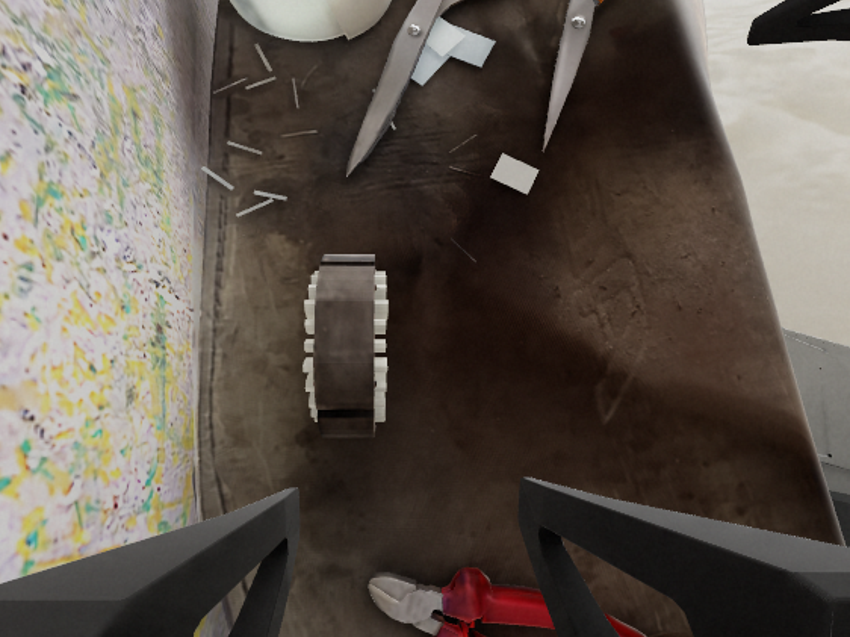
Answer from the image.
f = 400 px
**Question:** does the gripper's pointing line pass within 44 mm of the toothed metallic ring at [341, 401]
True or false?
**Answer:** True

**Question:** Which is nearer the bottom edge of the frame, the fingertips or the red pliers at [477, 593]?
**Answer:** The red pliers at [477, 593]

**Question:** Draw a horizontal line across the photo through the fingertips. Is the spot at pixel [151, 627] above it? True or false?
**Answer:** False

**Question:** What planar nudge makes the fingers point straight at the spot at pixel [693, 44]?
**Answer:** Right 249 mm, up 251 mm

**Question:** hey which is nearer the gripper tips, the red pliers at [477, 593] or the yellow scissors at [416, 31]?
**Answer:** The red pliers

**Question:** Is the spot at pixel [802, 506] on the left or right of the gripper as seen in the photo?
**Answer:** Right

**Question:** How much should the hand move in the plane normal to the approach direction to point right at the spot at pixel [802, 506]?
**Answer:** Right 267 mm, down 85 mm

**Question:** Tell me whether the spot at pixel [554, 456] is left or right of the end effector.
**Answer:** Right

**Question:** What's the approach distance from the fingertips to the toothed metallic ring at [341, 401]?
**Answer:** 67 mm

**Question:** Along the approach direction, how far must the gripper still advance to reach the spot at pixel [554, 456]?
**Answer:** 142 mm

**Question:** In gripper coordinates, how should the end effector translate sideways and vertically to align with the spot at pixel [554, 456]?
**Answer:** Right 107 mm, down 55 mm

